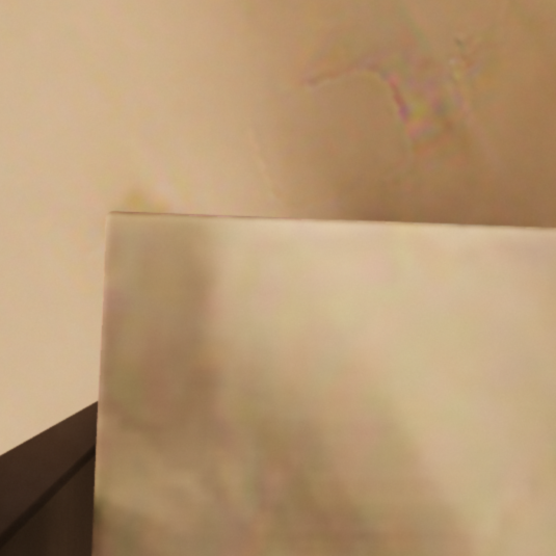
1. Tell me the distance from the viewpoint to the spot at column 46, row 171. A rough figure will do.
Close to 18 cm.
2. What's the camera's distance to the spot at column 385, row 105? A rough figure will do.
The spot at column 385, row 105 sits about 18 cm away.
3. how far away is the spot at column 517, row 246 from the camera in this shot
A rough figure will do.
Its depth is about 8 cm.
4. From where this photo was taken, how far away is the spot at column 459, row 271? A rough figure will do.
8 cm from the camera.
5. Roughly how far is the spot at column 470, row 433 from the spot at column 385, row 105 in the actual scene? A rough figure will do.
About 12 cm.
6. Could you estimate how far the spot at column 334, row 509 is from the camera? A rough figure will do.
Roughly 8 cm from the viewpoint.
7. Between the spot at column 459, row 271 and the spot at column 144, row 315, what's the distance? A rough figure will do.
approx 3 cm
